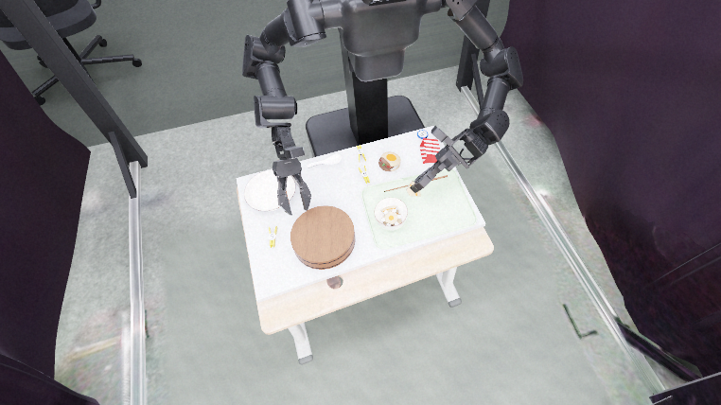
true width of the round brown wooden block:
0.21 m.
